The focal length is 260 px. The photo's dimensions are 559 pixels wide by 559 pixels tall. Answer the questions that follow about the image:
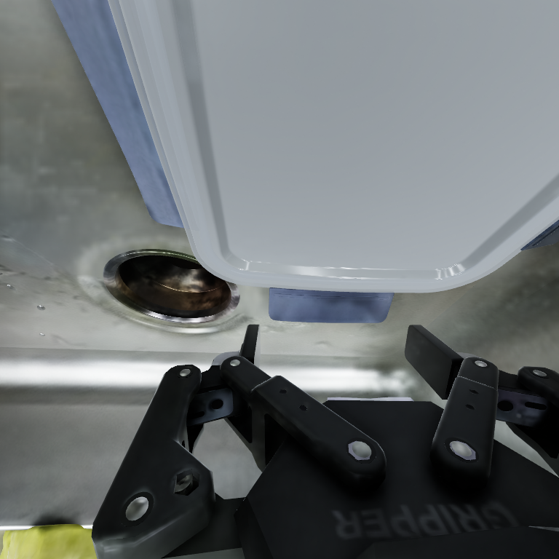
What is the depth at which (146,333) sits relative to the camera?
23.0 cm

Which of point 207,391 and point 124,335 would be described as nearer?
point 207,391

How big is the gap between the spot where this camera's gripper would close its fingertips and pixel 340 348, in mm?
96

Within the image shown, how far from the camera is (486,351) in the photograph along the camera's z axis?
19.3 cm

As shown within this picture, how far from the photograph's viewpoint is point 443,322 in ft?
0.67

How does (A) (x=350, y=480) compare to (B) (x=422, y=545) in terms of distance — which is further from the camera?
(A) (x=350, y=480)

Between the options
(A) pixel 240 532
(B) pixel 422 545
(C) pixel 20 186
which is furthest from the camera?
(C) pixel 20 186

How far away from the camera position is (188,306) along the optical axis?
0.23 metres

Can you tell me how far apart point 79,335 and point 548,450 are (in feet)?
0.99

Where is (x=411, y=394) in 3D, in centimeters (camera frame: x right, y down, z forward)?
(13.4, 11.7, 26.7)

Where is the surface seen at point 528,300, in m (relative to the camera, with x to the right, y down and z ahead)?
(0.150, 0.013, 0.158)

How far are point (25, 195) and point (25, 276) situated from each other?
0.244 ft

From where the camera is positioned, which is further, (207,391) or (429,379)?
(429,379)

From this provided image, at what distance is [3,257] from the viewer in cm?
14.9

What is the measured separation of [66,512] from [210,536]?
0.25m

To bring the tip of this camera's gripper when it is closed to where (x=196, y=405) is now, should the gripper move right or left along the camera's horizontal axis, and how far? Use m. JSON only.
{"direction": "left", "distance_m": 0.062}

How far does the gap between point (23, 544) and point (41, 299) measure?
7.10 inches

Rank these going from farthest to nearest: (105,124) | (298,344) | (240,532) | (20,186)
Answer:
(298,344) → (20,186) → (105,124) → (240,532)

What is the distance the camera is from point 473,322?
0.19 metres

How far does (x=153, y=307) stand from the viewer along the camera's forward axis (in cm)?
21.4

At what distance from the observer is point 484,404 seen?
0.08 metres

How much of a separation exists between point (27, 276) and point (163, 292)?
0.09 metres

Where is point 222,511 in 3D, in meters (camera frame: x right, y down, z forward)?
(-0.014, 0.055, 0.062)

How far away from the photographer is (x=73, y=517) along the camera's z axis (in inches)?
8.05

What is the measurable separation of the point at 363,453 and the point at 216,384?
0.06 m

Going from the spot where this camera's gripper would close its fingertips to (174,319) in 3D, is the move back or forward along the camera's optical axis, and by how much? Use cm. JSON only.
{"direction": "forward", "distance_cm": 5.3}

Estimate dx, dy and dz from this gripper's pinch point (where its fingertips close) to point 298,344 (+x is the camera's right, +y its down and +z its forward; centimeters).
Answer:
(-1.3, 3.0, 7.9)
